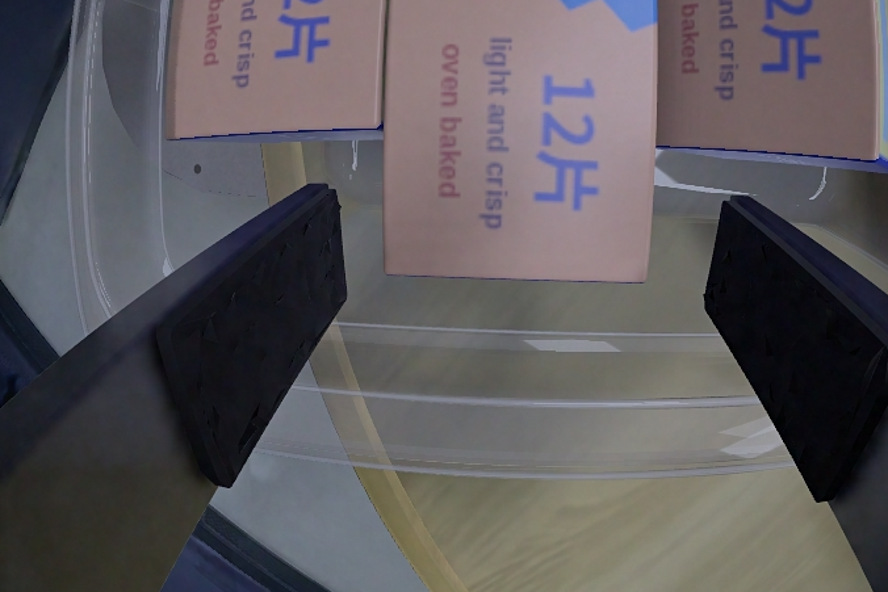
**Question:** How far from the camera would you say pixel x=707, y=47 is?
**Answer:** 9.5 cm

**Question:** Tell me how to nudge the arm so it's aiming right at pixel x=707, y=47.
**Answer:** right 3.7 cm and up 3.8 cm

